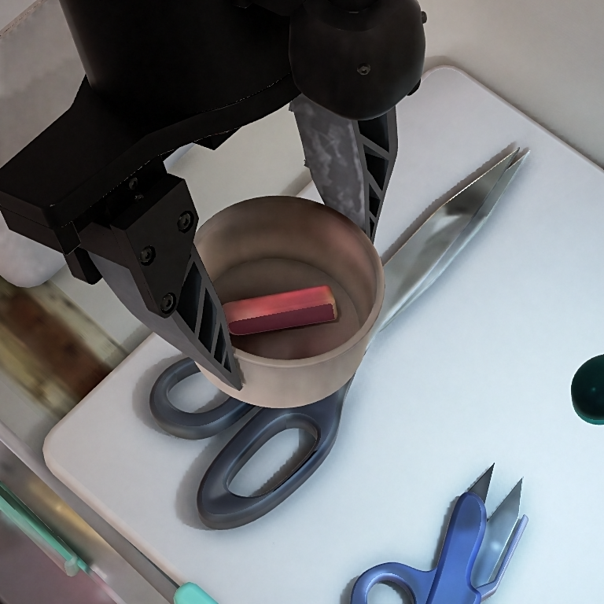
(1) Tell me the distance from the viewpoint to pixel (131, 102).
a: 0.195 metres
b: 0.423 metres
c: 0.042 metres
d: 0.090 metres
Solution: b
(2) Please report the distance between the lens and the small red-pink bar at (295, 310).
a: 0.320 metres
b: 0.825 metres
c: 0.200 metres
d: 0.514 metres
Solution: d
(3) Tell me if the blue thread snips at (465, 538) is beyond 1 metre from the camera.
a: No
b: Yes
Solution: a
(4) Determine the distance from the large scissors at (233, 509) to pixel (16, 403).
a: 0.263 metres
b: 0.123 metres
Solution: b
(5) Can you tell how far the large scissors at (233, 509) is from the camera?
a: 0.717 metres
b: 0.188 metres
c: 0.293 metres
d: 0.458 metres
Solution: a
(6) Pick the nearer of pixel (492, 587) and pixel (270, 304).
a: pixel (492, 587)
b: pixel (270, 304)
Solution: b
